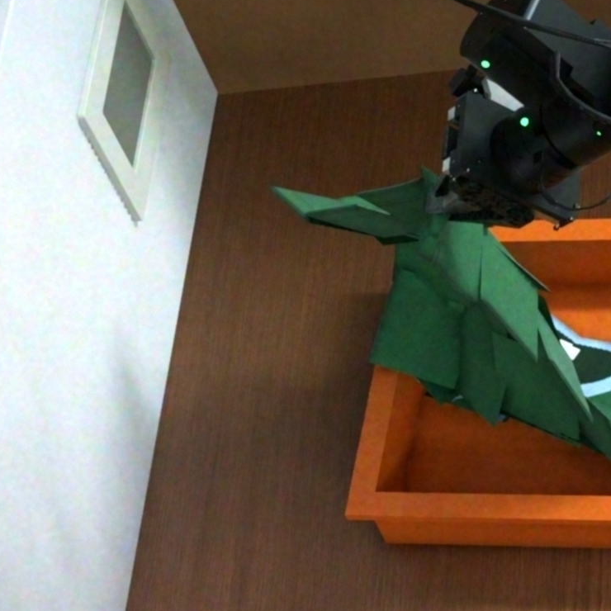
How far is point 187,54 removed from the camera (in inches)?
92.79

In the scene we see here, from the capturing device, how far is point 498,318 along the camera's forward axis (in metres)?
1.833

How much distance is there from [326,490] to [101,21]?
0.446m

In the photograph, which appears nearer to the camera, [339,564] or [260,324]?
[339,564]

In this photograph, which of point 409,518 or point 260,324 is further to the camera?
point 260,324

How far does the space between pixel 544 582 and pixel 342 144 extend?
528 millimetres

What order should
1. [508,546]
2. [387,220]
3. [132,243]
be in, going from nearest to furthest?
[387,220] → [508,546] → [132,243]

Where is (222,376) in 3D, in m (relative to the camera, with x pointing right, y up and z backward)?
(-0.074, -0.064, -2.230)

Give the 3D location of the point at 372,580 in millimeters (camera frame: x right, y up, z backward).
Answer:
(56, -228, -2062)

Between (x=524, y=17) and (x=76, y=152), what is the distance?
601 millimetres

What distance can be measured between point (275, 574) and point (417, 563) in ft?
0.404

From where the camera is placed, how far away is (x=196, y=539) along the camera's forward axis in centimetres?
213.7

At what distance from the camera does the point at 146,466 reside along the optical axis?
2185mm

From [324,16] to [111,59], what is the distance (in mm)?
260

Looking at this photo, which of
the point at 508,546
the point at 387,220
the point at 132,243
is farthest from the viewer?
the point at 132,243

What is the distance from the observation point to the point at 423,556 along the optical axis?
206.2 cm

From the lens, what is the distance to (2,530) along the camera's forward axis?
1.887 metres

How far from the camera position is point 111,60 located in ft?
7.049

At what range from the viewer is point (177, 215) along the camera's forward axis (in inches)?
90.61

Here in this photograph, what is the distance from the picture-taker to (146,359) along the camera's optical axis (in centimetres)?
220.2

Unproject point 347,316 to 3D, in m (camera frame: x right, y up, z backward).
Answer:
(0.037, -0.010, -2.230)

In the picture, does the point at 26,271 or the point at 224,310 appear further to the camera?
the point at 224,310

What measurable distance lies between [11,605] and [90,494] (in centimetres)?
18.5
